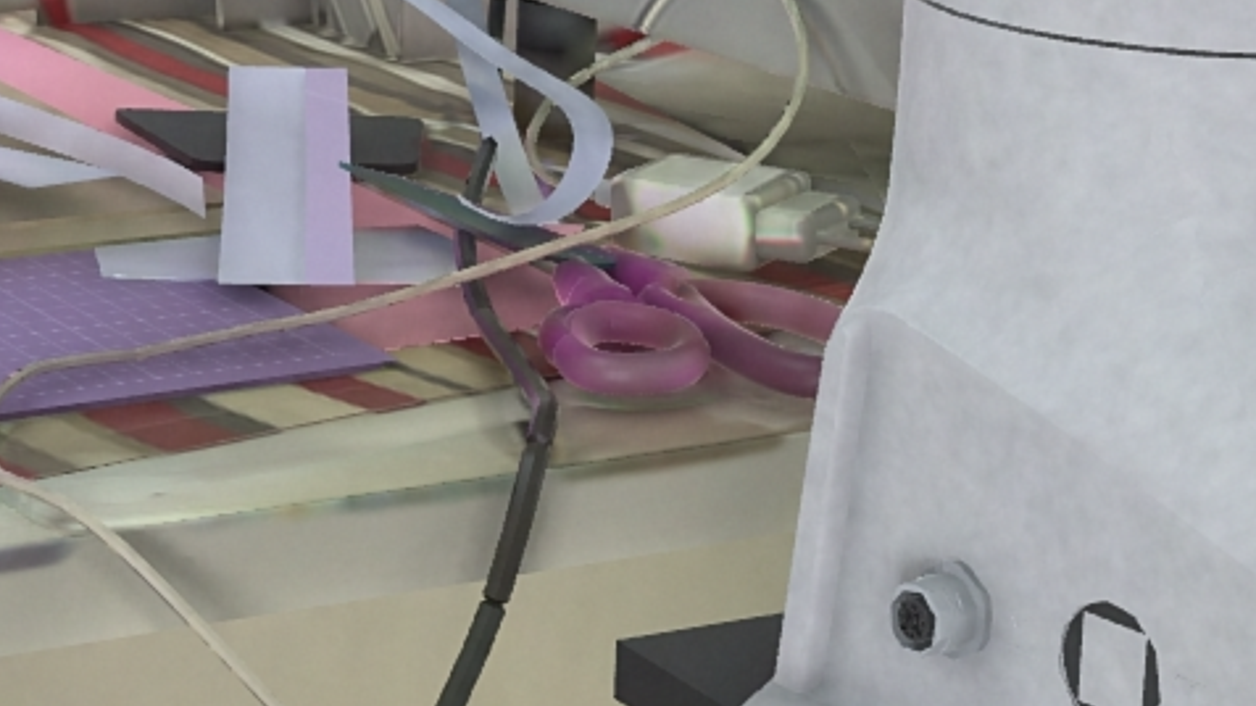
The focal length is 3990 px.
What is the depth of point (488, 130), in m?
1.223
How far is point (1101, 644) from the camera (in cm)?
69.2
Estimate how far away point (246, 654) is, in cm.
155.8
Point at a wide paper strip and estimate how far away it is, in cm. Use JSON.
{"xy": [285, 230], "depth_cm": 109.9}
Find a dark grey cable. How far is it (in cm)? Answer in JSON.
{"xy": [541, 422], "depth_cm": 93.2}
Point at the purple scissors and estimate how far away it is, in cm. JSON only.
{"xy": [670, 306], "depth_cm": 103.6}
